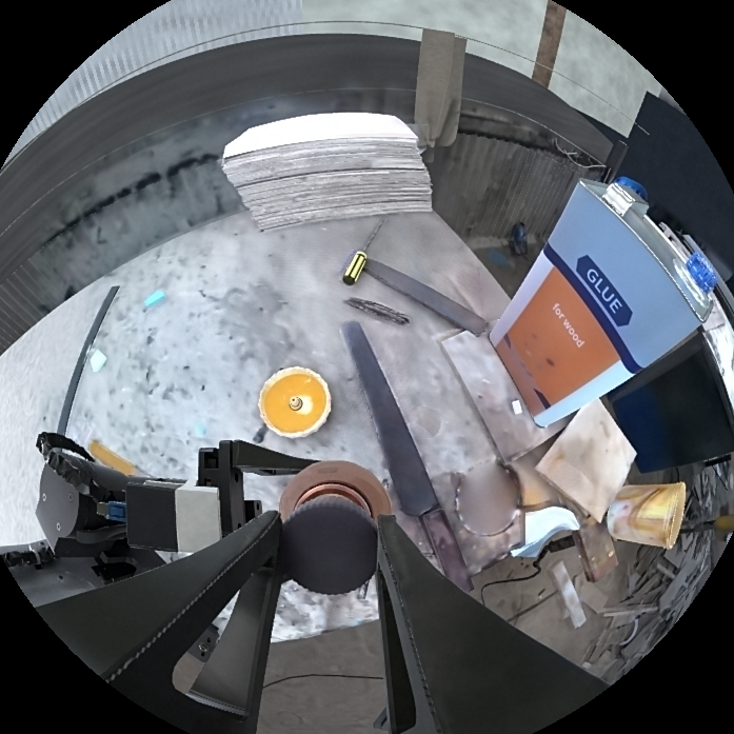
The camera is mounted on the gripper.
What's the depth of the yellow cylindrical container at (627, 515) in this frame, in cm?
23.7 centimetres.

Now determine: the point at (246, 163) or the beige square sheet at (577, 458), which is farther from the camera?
The point at (246, 163).

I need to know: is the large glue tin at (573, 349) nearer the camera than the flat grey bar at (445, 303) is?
Yes.

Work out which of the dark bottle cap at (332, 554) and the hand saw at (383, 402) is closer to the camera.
The dark bottle cap.

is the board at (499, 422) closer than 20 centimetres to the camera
No.

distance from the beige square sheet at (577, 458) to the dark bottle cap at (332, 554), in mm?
434 millimetres.

